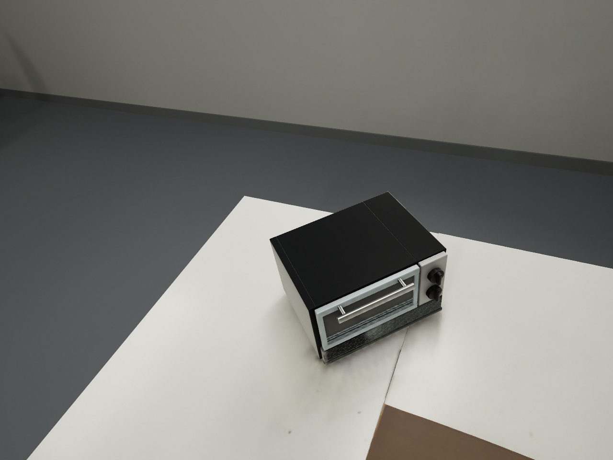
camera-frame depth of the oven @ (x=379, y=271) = 30.9 inches
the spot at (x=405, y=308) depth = 33.5 inches
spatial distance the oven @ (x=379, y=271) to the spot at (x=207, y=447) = 18.2 inches
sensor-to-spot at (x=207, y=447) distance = 30.8 inches
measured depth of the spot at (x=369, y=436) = 29.9 inches
